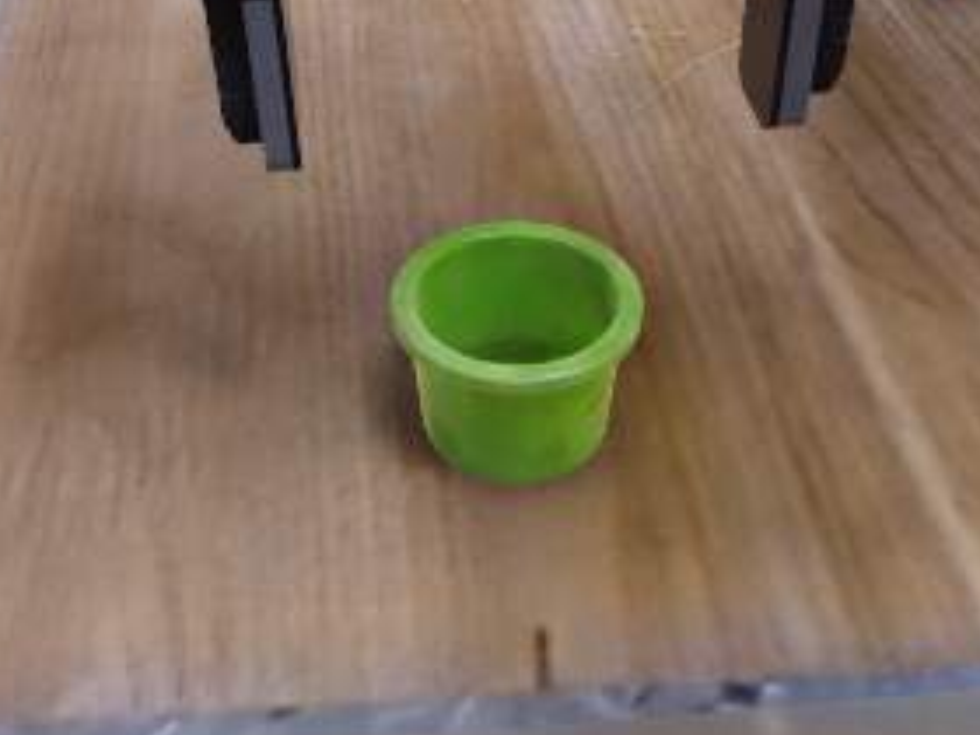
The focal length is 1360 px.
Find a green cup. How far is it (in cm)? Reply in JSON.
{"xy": [509, 414], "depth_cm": 27.2}
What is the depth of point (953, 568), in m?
0.262
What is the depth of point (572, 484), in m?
0.286
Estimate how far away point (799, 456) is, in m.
0.288
